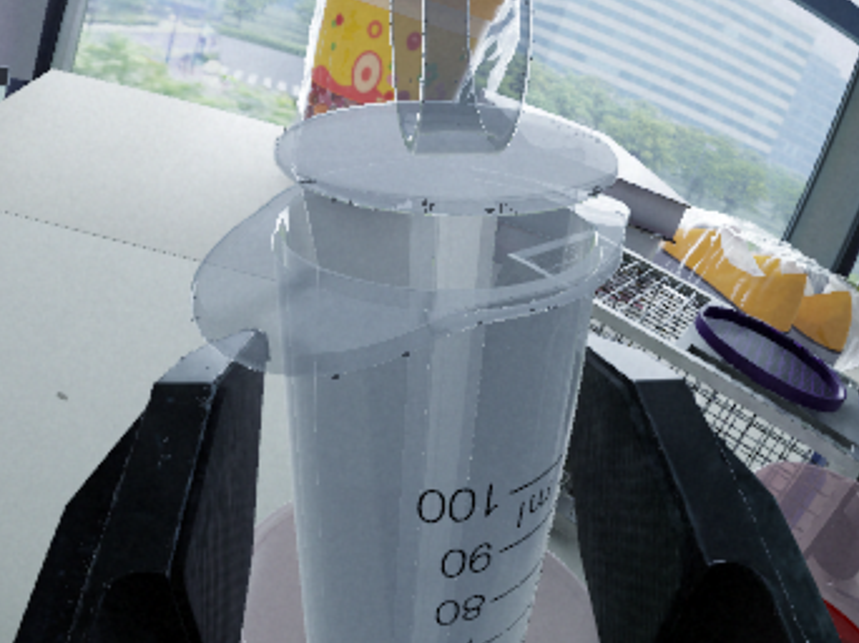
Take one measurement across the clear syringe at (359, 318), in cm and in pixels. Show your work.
True size ≈ 4.3 cm
Endpoints: (193, 276), (579, 375)
Size in pixels = √((579 - 193)² + (375 - 276)²) = 398 px
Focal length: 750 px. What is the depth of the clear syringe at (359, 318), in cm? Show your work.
Depth = focal length · true size / size in pixels = 750 · 4.3 / 398 = 8.1 cm
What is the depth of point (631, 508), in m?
0.069
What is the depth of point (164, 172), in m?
0.578
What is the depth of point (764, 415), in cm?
25.3
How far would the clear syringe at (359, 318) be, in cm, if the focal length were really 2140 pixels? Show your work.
Depth = focal length · true size / size in pixels = 2140 · 4.3 / 398 = 23.1 cm
